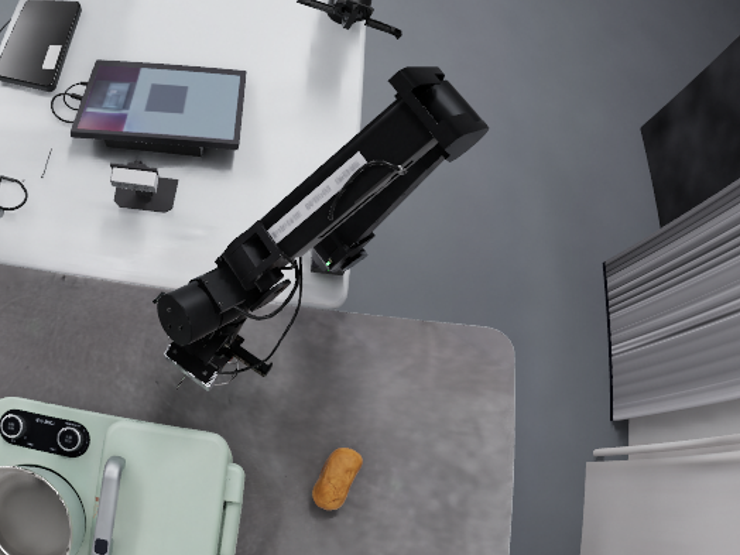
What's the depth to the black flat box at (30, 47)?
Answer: 86.5 centimetres
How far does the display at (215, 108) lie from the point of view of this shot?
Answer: 89.8 centimetres
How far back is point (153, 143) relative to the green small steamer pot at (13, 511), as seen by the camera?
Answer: 21.6 centimetres
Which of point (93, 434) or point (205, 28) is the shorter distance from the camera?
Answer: Point (93, 434)
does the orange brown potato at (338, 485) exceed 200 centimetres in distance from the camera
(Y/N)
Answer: N
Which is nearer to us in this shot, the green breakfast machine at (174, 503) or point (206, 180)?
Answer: The green breakfast machine at (174, 503)
